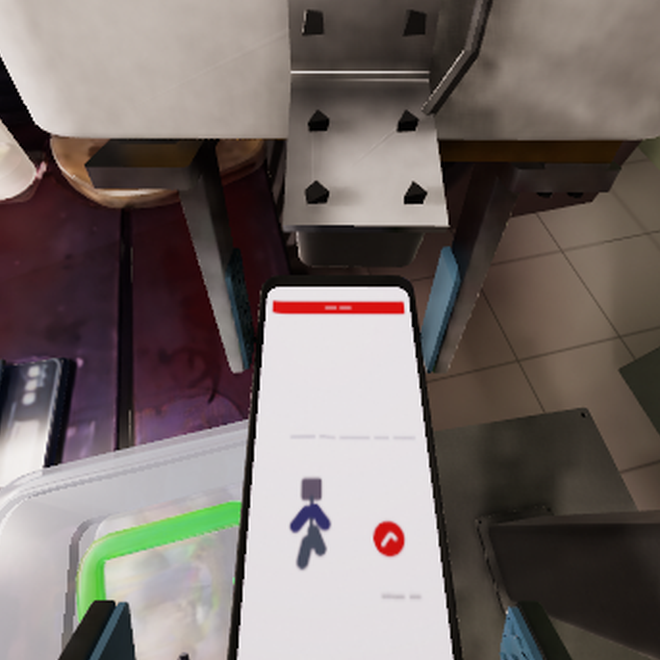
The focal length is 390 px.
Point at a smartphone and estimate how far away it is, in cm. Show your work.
Pixel: (355, 474)
Endpoints: (242, 481), (438, 481)
Size in pixels = 438 - 242 = 196 px
True size: about 7.4 cm
Depth = focal length * true size / size in pixels = 390 * 7.4 / 196 = 14.7 cm
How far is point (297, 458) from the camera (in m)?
0.150
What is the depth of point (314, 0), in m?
0.069
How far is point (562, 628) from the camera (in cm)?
78.1
